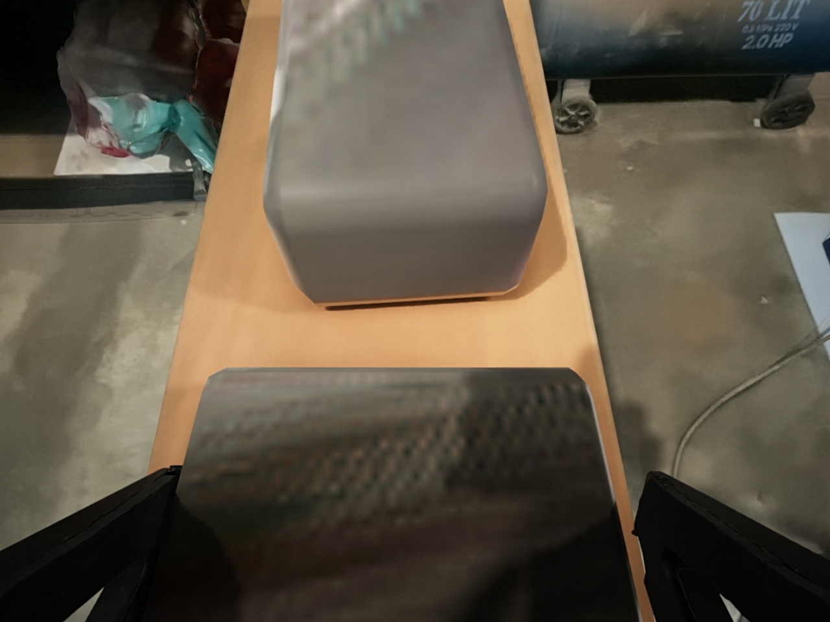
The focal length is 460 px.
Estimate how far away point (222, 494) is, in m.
0.082
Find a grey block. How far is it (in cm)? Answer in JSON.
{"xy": [417, 159], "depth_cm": 11.0}
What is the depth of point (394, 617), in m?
0.072
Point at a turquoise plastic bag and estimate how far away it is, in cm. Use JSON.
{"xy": [205, 153], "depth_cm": 90.6}
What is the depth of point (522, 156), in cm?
11.1
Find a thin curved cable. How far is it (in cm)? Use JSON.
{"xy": [720, 401], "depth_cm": 92.9}
